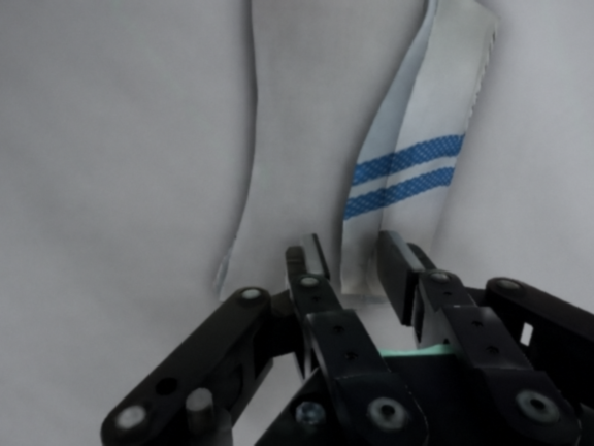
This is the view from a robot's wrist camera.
nearer the camera? the surface at column 397, row 299 or the surface at column 111, row 433
A. the surface at column 111, row 433 B. the surface at column 397, row 299
Answer: A
Would you say the surface at column 218, row 372 lies more than 7 inches from where the camera is?
A. Yes B. No
Answer: B
Depth order question: does the surface at column 171, row 168 come after the surface at column 75, row 428 going away from the camera?
A. Yes B. No
Answer: B
Can you measure the surface at column 171, row 168 to the surface at column 198, row 19?
A. 1.2 inches B. 2.4 inches
Answer: B
